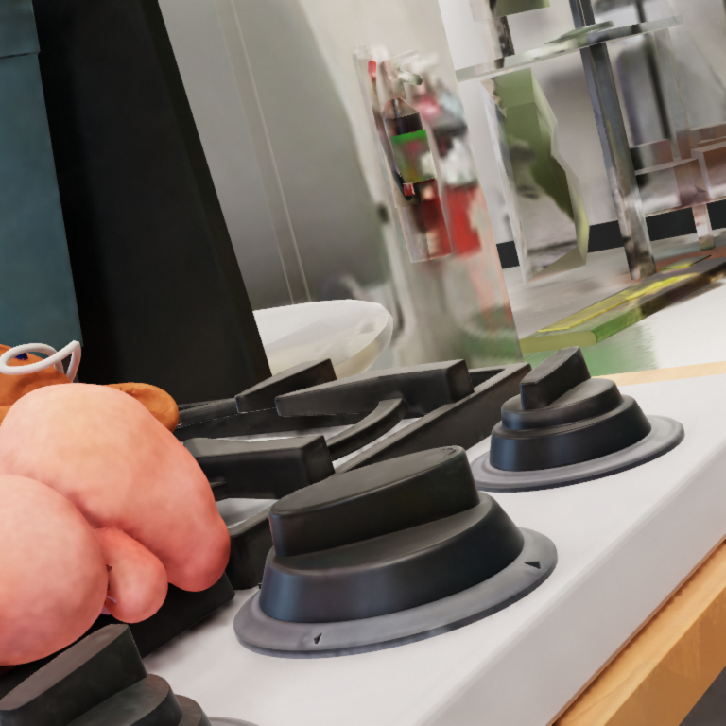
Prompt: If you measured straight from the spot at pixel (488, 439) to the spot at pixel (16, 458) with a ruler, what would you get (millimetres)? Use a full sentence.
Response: The spot at pixel (16, 458) lies at a distance from the spot at pixel (488, 439) of about 147 millimetres.

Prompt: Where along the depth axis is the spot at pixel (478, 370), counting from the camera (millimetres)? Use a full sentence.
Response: The spot at pixel (478, 370) is at a depth of 415 millimetres.

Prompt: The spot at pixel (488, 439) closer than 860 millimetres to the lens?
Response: Yes

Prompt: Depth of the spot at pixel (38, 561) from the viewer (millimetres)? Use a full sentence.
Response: The distance between the camera and the spot at pixel (38, 561) comes out to 240 millimetres.

